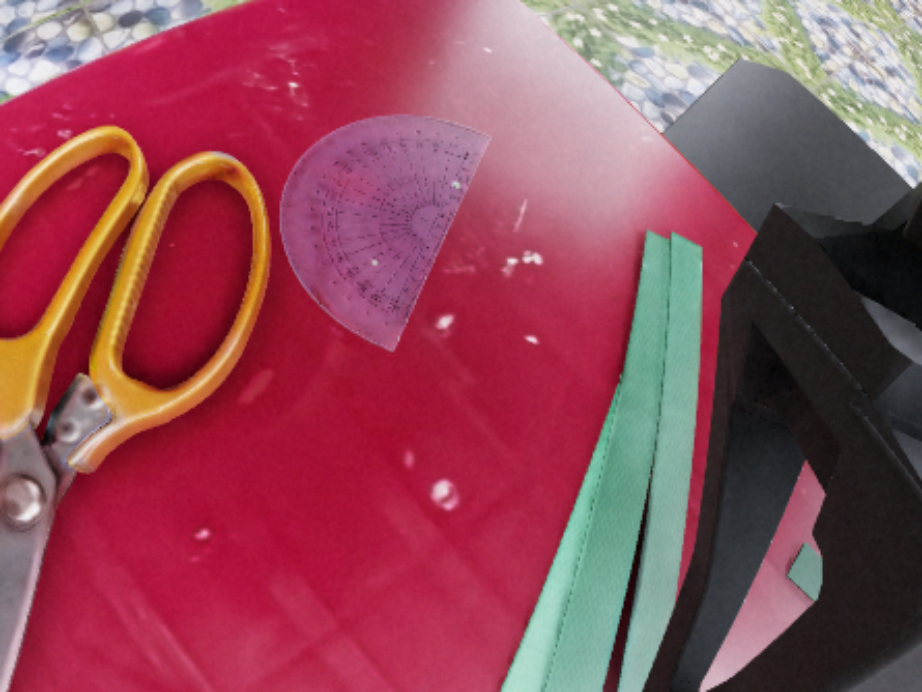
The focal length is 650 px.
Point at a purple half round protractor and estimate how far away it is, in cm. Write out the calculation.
Position in the image: (344, 195)
Edges: (290, 175), (441, 244)
Size in pixels = √((441 − 290)² + (244 − 175)²) = 166 px
Real size ≈ 5.8 cm
Depth = focal length × real size / size in pixels = 650 × 5.8 / 166 = 22.7 cm
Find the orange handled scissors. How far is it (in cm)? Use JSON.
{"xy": [15, 566], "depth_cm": 12.5}
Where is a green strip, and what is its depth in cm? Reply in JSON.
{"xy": [682, 386], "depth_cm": 21.6}
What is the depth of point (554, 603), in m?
0.169
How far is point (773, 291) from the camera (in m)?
0.078
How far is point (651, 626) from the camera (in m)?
0.170
